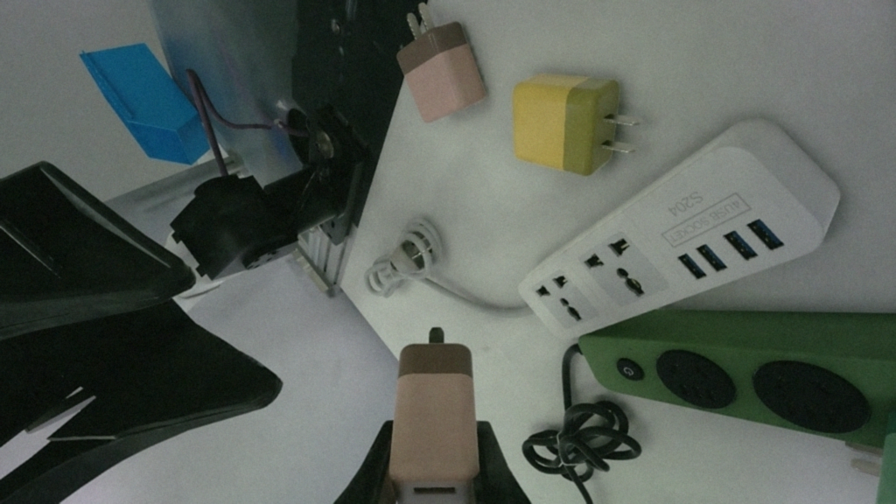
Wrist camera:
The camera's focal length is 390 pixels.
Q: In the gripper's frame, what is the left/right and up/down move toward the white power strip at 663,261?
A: You'd go 102 mm right and 62 mm up.
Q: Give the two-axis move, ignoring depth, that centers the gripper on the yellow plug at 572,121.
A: Jog 61 mm right and 125 mm up.
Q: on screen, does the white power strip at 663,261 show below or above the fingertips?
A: The white power strip at 663,261 appears above the fingertips in the camera image.
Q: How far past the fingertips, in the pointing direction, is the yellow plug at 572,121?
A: It's 60 mm.
